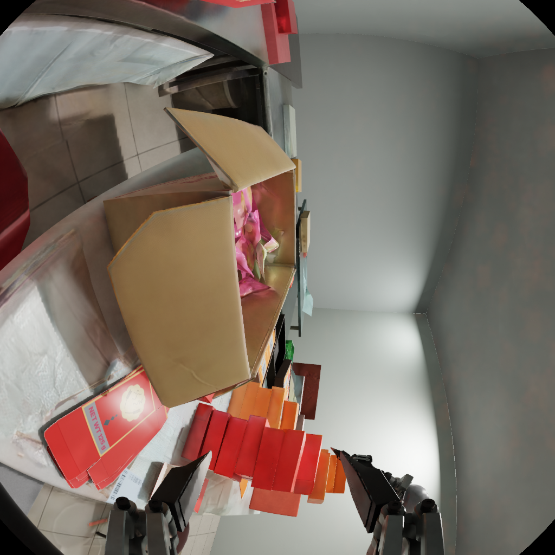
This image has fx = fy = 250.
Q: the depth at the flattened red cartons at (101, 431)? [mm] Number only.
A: 251
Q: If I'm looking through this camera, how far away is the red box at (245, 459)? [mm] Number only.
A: 467
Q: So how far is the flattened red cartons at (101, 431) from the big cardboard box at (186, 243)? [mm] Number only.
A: 300
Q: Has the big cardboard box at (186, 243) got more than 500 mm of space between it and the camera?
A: No.
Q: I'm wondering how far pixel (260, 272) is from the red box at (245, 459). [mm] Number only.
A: 454
